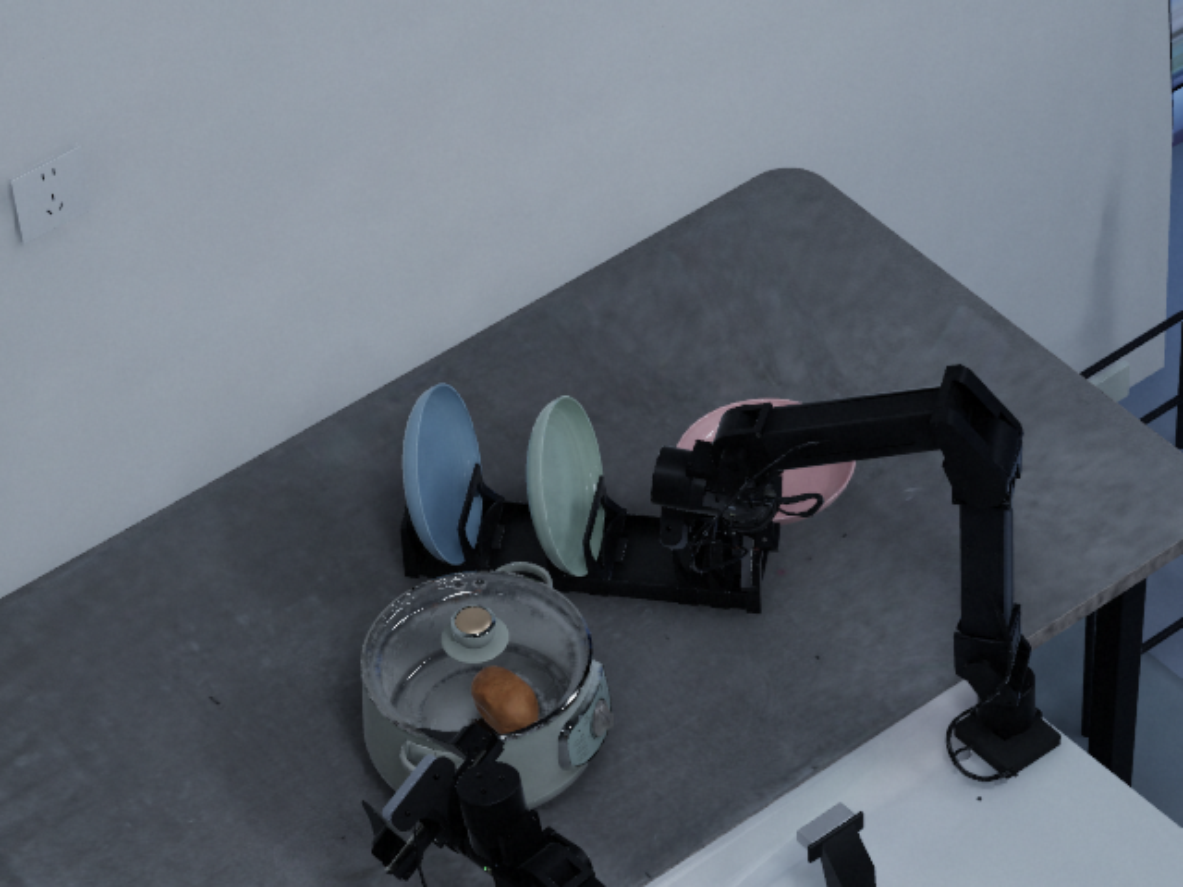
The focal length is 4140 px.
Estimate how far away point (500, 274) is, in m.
4.792
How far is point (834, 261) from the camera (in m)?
4.881
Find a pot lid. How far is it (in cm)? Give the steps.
Position in the image: (431, 675)
Opposite edges: (362, 651), (591, 657)
Apparent size = √((591 - 362)² + (657 - 651)²) = 229 px
Actual size ≈ 23.7 cm
Distance = focal length × actual size / apparent size = 4140 × 23.7 / 229 = 428.5 cm
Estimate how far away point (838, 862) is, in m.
4.099
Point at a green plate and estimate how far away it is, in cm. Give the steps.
Position in the image: (559, 427)
Opposite edges: (564, 395), (564, 572)
Apparent size = 572 - 395 = 177 px
Actual size ≈ 19.9 cm
Distance = focal length × actual size / apparent size = 4140 × 19.9 / 177 = 465.5 cm
